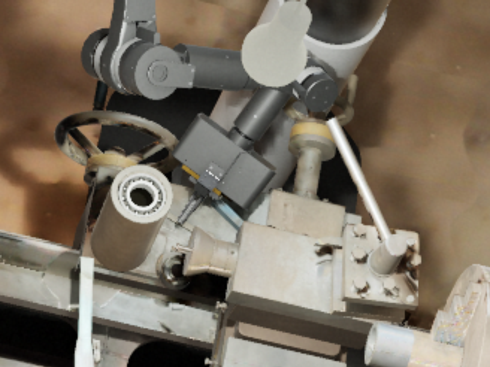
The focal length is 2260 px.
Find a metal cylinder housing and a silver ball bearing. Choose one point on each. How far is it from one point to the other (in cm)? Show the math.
Metal cylinder housing: pixel (114, 242), depth ≈ 333.8 cm
Silver ball bearing: pixel (151, 182), depth ≈ 329.6 cm
Difference across the image ≈ 10.4 cm
Depth difference = 333.8 - 329.6 = 4.2 cm
Distance = √(difference across the image² + depth difference²) = √(10.4² + 4.2²) = 11.2 cm
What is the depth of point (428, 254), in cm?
435.6
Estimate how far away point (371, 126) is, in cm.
443.4
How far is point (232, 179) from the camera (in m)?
3.40
